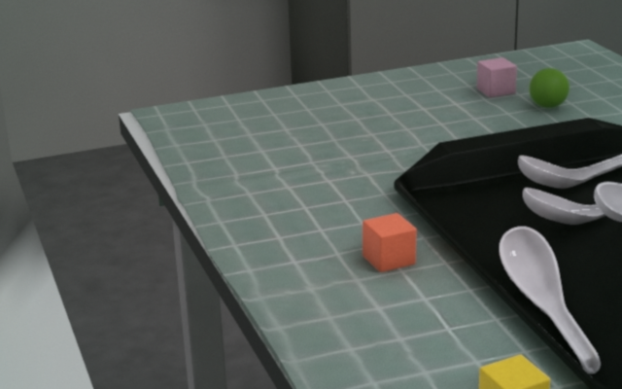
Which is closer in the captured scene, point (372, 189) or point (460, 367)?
point (460, 367)

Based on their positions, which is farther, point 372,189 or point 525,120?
point 525,120

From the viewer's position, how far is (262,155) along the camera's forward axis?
115.2 cm

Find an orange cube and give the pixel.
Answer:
[384, 252]

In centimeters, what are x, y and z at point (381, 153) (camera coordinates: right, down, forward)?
(7.0, -4.1, 114.6)

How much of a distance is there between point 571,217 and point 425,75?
42.3 cm

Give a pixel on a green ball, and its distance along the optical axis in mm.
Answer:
(546, 90), 1217 mm

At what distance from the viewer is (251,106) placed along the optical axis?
1.276 m

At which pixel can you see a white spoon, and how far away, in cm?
(579,213), 99.8 cm

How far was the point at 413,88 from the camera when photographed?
51.53 inches

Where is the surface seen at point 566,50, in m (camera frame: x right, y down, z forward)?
(0.313, -0.177, 1.415)

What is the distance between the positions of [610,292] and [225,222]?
0.338m

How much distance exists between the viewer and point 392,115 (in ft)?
4.061

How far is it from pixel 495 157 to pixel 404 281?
8.67 inches

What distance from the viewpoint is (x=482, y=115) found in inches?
48.38

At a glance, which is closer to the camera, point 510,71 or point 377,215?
point 377,215

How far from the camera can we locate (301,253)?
3.155 feet

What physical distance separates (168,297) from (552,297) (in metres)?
1.606

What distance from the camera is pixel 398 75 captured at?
1.352 meters

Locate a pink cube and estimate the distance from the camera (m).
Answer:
[504, 73], 1.268 m

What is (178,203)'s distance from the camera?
106.3 centimetres
